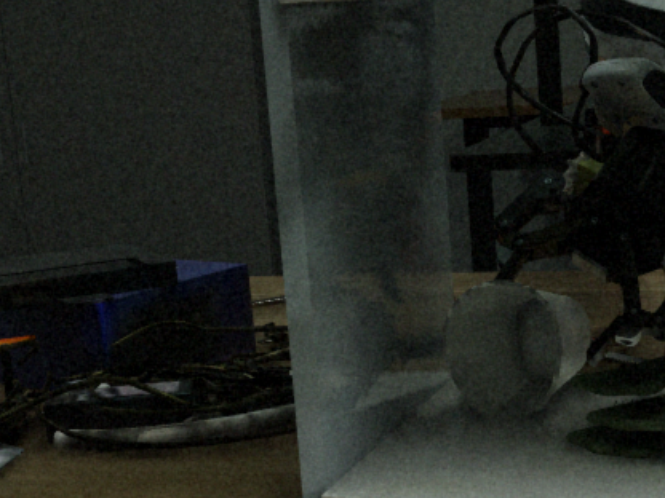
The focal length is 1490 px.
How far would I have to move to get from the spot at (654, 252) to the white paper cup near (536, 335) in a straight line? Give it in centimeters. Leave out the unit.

10.7

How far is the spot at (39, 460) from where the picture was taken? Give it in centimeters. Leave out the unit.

106.0

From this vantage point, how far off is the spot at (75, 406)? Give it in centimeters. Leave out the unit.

108.9

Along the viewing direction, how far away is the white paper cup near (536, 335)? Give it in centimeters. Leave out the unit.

110.9

